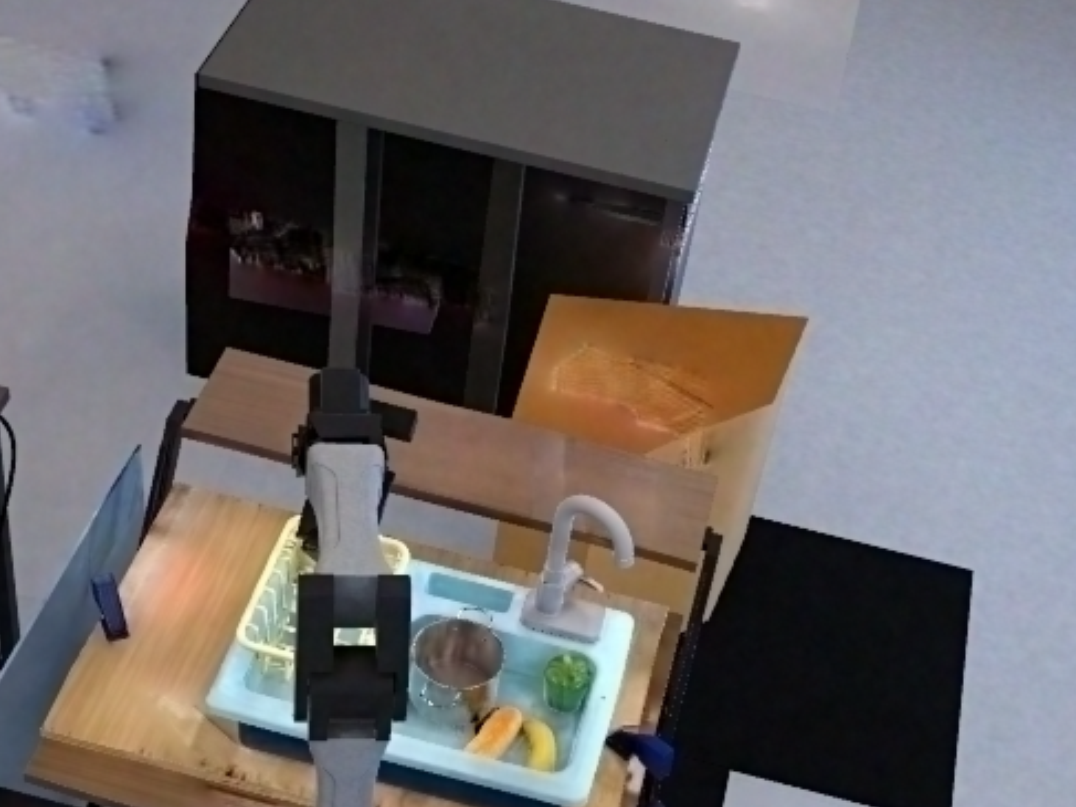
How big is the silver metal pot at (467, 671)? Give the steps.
Physical size ≈ 12.3 cm
Edges: (454, 724), (460, 608)
Size in the image = √((460 − 454)² + (724 − 608)²) = 116 px
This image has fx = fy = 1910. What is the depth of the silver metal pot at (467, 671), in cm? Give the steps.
Distance = focal length × physical size / size in the image = 1910 × 12.3 / 116 = 202.5 cm
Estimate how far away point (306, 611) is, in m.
1.501
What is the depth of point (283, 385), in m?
2.191
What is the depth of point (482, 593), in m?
2.014
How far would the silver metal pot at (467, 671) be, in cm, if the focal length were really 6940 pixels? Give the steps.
Distance = focal length × physical size / size in the image = 6940 × 12.3 / 116 = 735.9 cm
